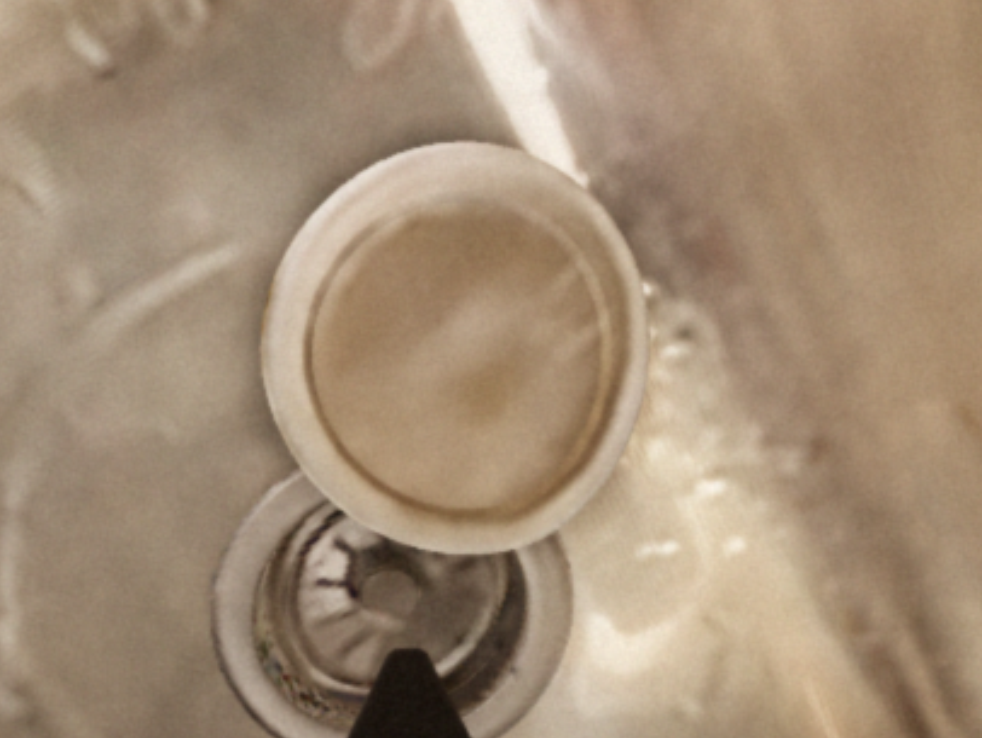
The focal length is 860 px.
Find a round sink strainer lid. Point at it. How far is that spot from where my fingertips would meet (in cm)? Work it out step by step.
Where the fingertips would meet: at (407, 684), depth: about 11.2 cm
Round sink strainer lid: at (463, 385), depth: about 21.1 cm
Ahead = object depth - fingertip depth = 21.1 - 11.2 = 9.9 cm
Right of the fingertips: about 1.5 cm
Down from the fingertips: about -5.2 cm
Straight-line distance = sqrt(ahead^2 + right^2 + down^2) = sqrt(9.9^2 + 1.5^2 + (-5.2)^2) = 11.3 cm
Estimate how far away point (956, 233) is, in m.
0.15
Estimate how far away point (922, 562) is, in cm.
21.6
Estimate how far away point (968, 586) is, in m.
0.21
